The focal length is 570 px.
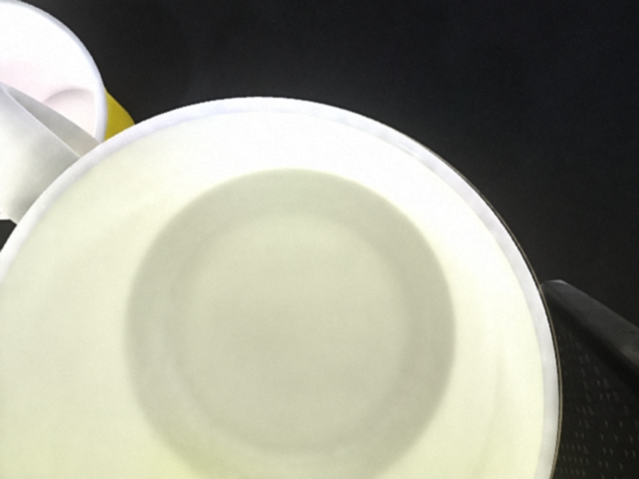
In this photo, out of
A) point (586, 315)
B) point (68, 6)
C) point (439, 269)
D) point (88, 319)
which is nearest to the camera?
point (586, 315)

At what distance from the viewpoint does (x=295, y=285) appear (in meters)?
0.162

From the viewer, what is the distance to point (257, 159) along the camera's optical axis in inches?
5.17

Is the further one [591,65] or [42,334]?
[591,65]

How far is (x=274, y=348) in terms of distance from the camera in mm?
161

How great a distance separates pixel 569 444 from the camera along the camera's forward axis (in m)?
0.082

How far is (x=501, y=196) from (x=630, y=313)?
8.6 cm

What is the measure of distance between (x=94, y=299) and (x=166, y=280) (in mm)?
37

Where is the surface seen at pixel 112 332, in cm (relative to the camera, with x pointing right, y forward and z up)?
(-5.1, 14.0, -2.3)

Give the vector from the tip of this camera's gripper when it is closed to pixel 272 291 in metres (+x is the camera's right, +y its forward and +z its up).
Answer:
(-0.006, 0.062, 0.001)

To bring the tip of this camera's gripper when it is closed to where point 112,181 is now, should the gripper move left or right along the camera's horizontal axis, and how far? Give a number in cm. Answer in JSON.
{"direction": "left", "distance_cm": 2.5}

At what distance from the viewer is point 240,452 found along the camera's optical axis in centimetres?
15.8

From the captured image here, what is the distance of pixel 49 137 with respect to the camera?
92 mm

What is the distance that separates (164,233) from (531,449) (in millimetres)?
106

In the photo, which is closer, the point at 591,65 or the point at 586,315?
the point at 586,315

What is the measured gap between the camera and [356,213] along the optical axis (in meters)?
0.161

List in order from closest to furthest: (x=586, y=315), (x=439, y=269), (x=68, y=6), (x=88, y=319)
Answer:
(x=586, y=315) < (x=88, y=319) < (x=439, y=269) < (x=68, y=6)

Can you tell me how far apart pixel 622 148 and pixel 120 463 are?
26.3cm

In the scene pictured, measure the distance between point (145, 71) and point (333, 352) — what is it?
183 millimetres

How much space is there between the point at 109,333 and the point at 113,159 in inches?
2.71

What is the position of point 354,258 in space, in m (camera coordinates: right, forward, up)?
(0.010, 0.162, -0.006)

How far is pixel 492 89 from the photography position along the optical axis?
0.277 m

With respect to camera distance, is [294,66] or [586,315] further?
[294,66]

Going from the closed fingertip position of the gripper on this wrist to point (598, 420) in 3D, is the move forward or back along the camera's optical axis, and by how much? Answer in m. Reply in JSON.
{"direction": "back", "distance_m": 0.025}

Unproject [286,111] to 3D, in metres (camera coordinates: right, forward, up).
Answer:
(-0.005, 0.079, 0.018)

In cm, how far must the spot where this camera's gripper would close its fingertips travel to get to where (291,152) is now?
4.2

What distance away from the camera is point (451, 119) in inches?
10.89
